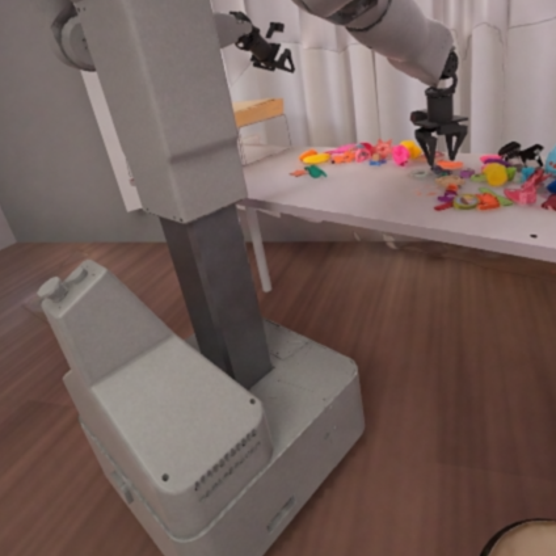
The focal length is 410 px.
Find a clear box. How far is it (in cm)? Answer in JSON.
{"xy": [261, 135], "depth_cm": 135.6}
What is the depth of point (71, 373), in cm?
76.5
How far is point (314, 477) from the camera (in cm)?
89.7
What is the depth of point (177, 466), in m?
0.663
